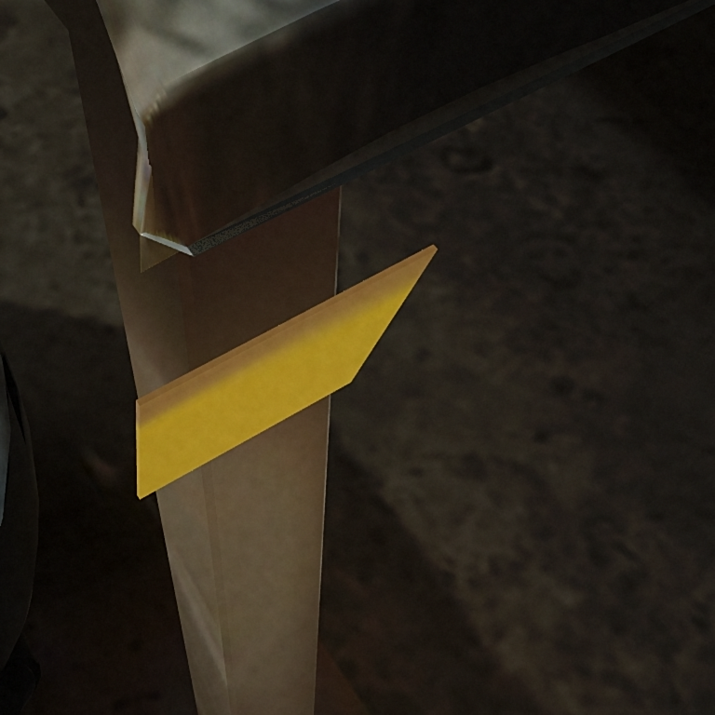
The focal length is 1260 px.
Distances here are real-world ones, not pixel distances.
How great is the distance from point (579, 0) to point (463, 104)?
36 mm

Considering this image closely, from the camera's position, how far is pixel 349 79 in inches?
10.43

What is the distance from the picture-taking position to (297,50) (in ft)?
0.81

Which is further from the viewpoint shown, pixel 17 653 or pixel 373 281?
pixel 17 653

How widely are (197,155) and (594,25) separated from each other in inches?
4.50

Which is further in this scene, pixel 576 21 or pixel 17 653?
pixel 17 653

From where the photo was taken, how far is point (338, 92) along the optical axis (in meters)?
0.27

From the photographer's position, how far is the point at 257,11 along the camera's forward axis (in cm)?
24.6

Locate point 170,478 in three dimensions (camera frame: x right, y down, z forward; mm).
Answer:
(-51, 33, 341)

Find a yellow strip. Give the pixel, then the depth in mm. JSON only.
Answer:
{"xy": [281, 354], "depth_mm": 270}

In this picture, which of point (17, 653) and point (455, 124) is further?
point (17, 653)

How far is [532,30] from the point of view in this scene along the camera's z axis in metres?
0.29

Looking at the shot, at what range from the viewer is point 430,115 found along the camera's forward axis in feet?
0.97

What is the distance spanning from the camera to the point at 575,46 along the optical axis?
0.31 meters

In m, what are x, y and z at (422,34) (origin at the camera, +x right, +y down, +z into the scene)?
(0.014, -0.069, 0.269)

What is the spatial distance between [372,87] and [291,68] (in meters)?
0.03

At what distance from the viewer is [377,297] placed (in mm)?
272

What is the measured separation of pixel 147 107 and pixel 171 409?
0.06 meters
